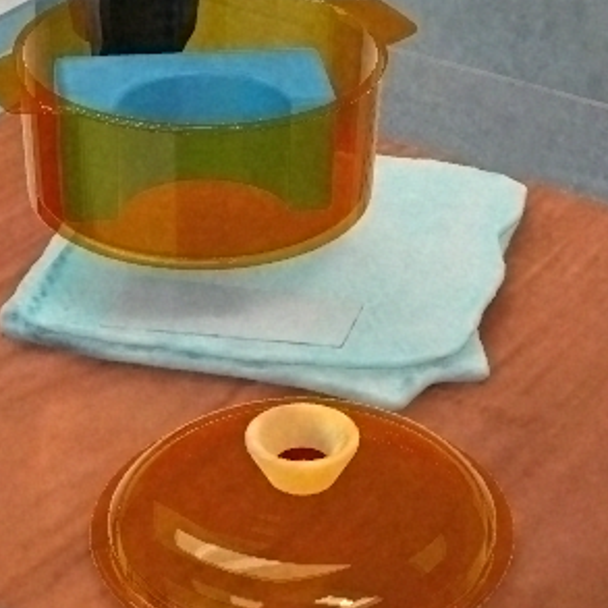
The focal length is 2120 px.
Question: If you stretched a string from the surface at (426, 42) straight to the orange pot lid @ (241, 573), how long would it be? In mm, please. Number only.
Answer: 322

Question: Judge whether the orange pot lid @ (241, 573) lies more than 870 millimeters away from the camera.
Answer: No

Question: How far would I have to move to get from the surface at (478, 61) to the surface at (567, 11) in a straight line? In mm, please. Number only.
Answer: 37

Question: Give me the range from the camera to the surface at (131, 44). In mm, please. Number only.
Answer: 532

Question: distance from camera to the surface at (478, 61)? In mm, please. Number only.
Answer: 690

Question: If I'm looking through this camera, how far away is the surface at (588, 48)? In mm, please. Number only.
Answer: 668

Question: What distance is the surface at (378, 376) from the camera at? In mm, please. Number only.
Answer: 492

